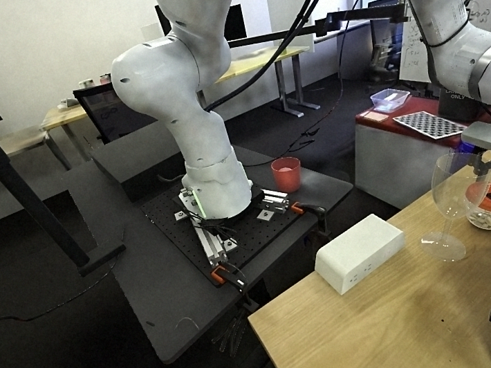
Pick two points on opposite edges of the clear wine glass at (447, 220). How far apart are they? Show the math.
Real size ≈ 21.9 cm
Edge pixels: (435, 258), (470, 153)
Size in the image = √((470 − 435)² + (258 − 153)²) = 111 px
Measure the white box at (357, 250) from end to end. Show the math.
Real size ≈ 18.3 cm
Edge pixels: (323, 277), (391, 224)
Size in the image = √((391 − 323)² + (277 − 224)²) = 86 px
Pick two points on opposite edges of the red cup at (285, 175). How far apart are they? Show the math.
Real size ≈ 10.7 cm
Edge pixels: (285, 157), (285, 192)
Size in the image = 192 − 157 = 35 px
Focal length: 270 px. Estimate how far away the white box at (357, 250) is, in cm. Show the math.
Distance = focal length × real size / size in the image = 270 × 18.3 / 86 = 57.5 cm
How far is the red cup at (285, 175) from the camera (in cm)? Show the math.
Distance = focal length × real size / size in the image = 270 × 10.7 / 35 = 82.5 cm
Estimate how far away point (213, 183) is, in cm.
59.6
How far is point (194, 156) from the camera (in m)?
0.561
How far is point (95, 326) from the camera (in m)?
1.451
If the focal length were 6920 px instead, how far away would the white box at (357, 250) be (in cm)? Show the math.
Distance = focal length × real size / size in the image = 6920 × 18.3 / 86 = 1472.5 cm
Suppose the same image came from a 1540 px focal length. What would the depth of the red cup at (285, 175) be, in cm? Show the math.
Distance = focal length × real size / size in the image = 1540 × 10.7 / 35 = 470.8 cm
